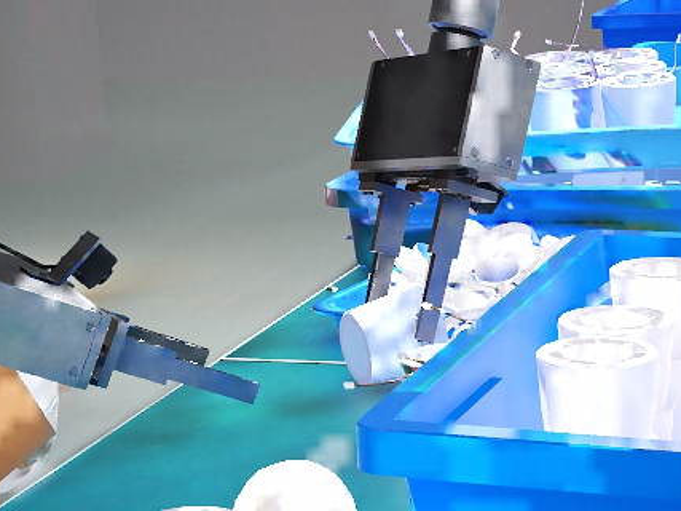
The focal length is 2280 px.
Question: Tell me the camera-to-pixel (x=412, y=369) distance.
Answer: 131 centimetres or so.

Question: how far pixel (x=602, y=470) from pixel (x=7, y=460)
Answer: Around 226 centimetres.

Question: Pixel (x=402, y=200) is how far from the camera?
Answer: About 153 centimetres from the camera.

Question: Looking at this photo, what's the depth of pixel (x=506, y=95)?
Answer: Maybe 143 centimetres.

